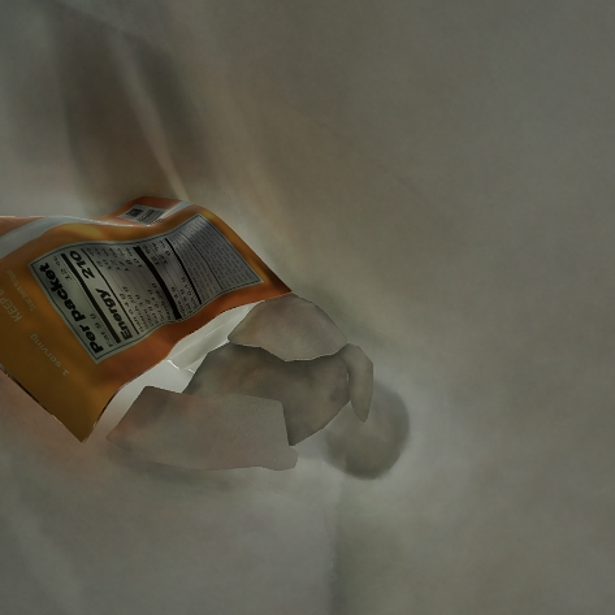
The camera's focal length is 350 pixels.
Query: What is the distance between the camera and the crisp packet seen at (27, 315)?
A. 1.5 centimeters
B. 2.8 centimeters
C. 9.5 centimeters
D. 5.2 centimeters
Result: C.
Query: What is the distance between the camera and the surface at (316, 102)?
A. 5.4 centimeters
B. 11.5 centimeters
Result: B.
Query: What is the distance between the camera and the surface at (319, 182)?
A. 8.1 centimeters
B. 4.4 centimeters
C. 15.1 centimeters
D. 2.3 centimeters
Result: C.
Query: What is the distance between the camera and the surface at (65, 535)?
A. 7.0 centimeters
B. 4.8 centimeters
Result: A.
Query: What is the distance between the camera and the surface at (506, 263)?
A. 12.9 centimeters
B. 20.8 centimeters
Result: A.
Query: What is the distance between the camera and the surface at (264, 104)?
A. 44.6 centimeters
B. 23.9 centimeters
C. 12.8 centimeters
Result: C.
